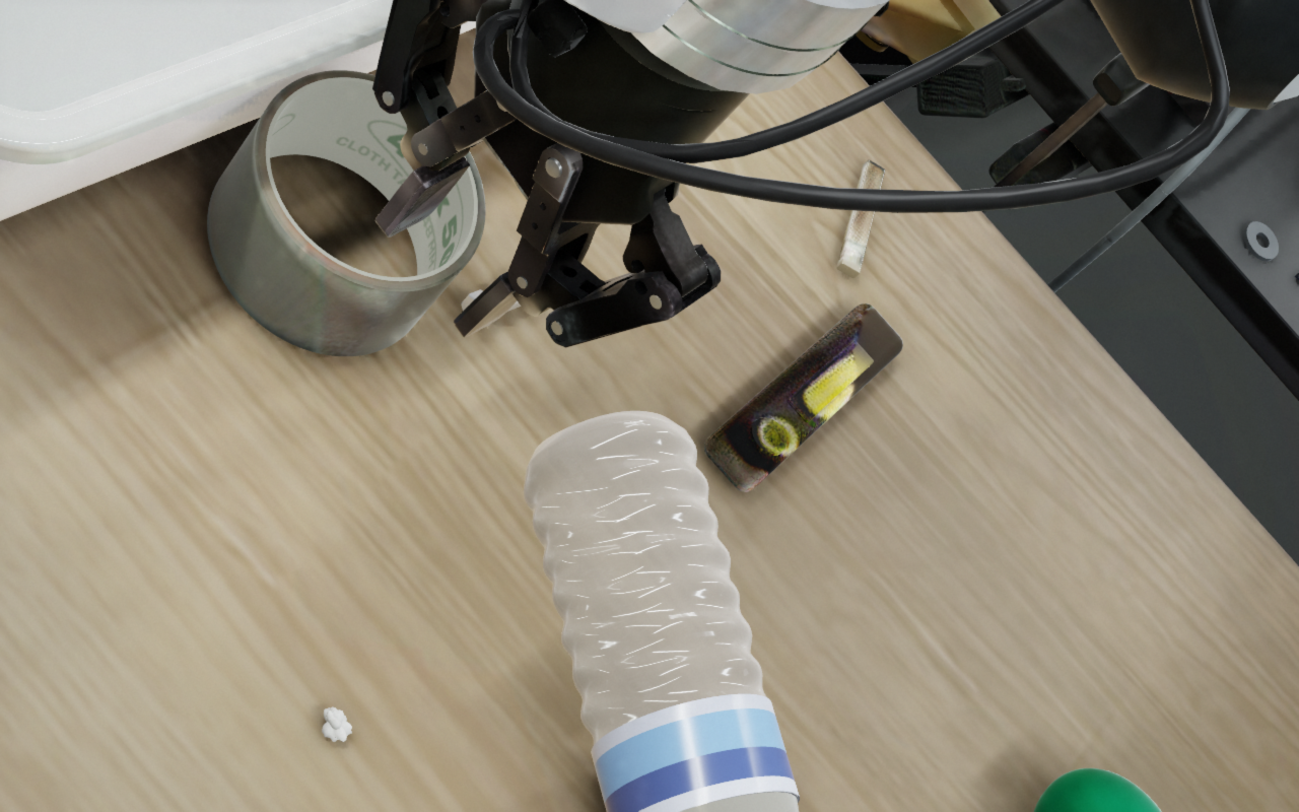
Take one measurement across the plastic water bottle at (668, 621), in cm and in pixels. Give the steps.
Actual size ≈ 6.0 cm
Edge pixels: (566, 651), (739, 602)
Apparent size = √((739 − 566)² + (651 − 602)²) = 180 px
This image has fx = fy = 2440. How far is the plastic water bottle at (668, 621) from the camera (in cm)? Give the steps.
Depth = focal length × actual size / apparent size = 2440 × 6.0 / 180 = 81.3 cm
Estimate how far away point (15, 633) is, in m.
0.742
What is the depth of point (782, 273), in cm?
97.3
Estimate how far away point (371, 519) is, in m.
0.824
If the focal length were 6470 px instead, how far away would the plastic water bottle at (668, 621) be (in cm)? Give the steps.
Depth = focal length × actual size / apparent size = 6470 × 6.0 / 180 = 215.7 cm
